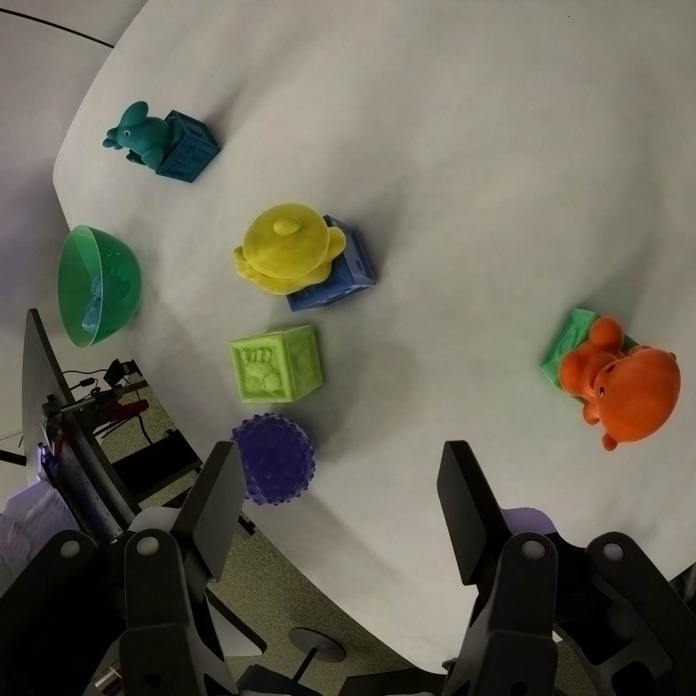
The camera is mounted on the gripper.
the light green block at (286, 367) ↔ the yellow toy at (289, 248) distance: 11.7 centimetres.
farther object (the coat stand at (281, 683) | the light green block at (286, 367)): The coat stand.
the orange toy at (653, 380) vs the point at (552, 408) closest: The orange toy at (653, 380).
